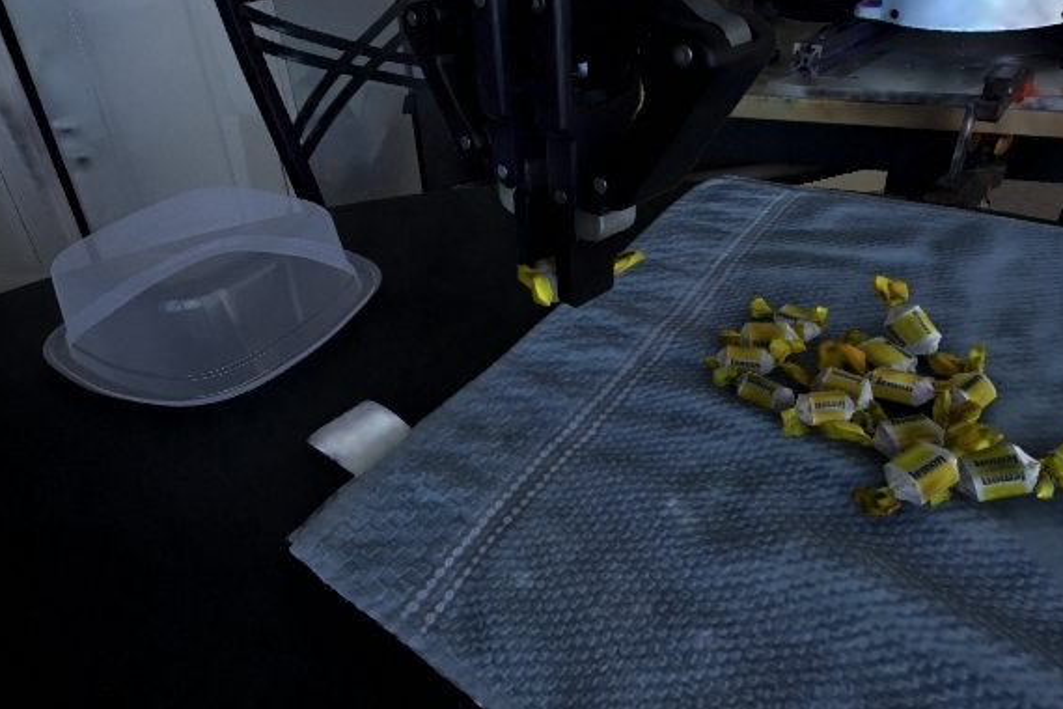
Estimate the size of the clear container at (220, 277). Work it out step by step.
Actual size ≈ 18.1 cm
Edge pixels: (55, 369), (335, 229)
Size in the image = sqrt((335 - 55)^2 + (369 - 229)^2) = 313 px
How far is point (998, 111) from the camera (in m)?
0.511
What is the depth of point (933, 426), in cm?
28.5
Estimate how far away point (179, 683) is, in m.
0.254
